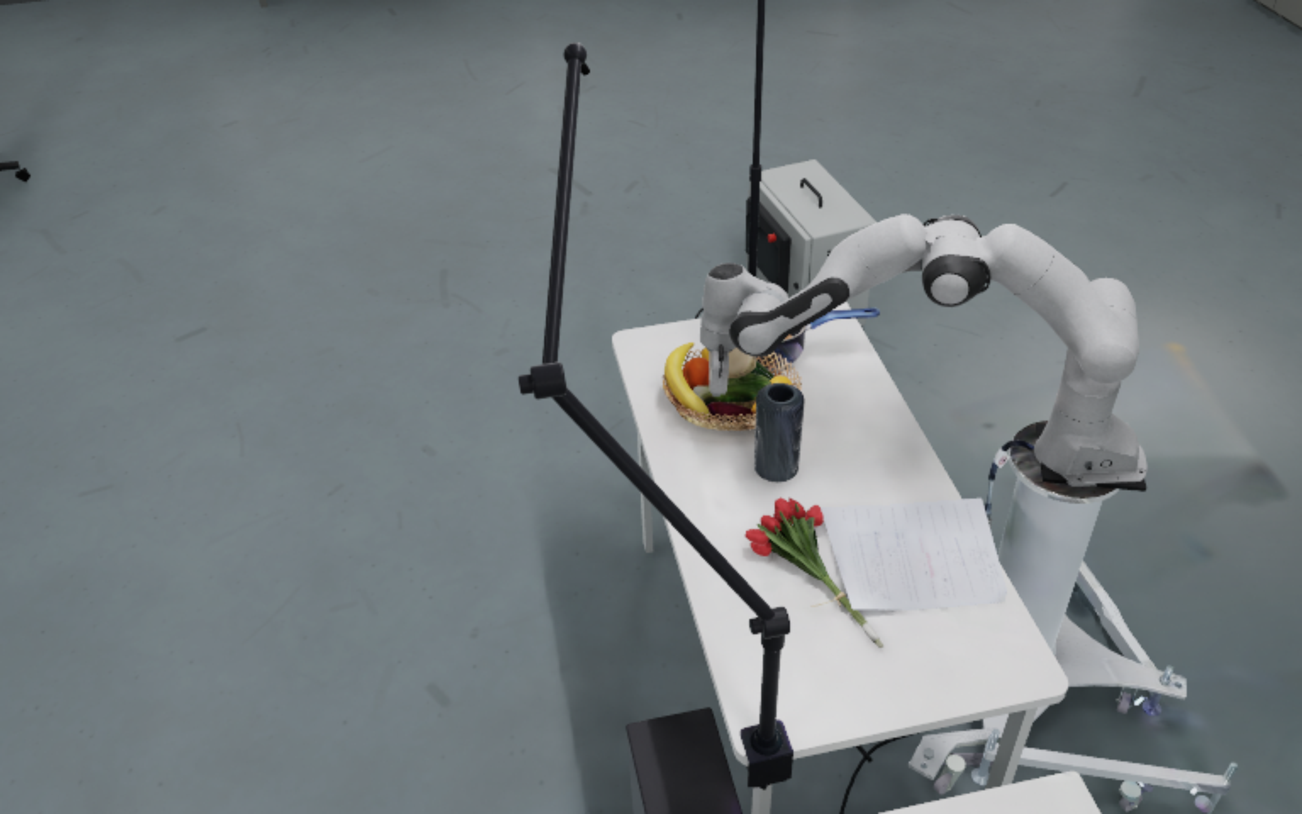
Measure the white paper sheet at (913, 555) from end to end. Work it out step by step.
Actual span ≈ 31.5 cm
Edges: (835, 560), (996, 551)
Span in the image = √((996 - 835)² + (560 - 551)²) = 161 px
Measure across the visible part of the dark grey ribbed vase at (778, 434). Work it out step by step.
Actual span ≈ 20.7 cm
Edges: (776, 481), (781, 383)
Span in the image = √((781 - 776)² + (481 - 383)²) = 98 px
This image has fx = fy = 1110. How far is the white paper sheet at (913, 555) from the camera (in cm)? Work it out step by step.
Distance from the camera = focal length · actual span / span in the image = 1110 · 31.5 / 161 = 217.2 cm
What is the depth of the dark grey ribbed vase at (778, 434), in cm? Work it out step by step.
Distance from the camera = focal length · actual span / span in the image = 1110 · 20.7 / 98 = 234.5 cm
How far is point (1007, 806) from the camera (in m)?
1.764
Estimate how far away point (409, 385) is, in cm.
376.7
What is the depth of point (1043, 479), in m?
2.299
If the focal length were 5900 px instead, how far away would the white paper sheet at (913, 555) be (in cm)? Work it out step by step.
Distance from the camera = focal length · actual span / span in the image = 5900 · 31.5 / 161 = 1154.3 cm
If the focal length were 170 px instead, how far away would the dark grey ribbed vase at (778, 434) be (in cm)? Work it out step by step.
Distance from the camera = focal length · actual span / span in the image = 170 · 20.7 / 98 = 35.9 cm
